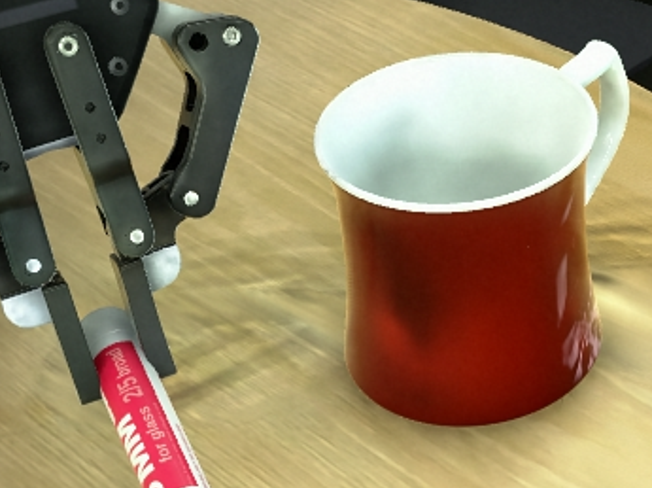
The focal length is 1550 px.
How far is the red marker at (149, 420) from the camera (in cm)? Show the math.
Actual size ≈ 1.7 cm
Edges: (119, 434), (173, 410)
Apparent size = √((173 - 119)² + (434 - 410)²) = 59 px
Distance from the camera = focal length × actual size / apparent size = 1550 × 1.7 / 59 = 44.7 cm
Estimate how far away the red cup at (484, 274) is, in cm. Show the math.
Actual size ≈ 12.9 cm
Edges: (465, 53), (498, 423)
Apparent size = √((498 - 465)² + (423 - 53)²) = 371 px
Distance from the camera = focal length × actual size / apparent size = 1550 × 12.9 / 371 = 53.9 cm
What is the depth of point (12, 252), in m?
0.43
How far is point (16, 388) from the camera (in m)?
0.56
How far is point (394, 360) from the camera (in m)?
0.52
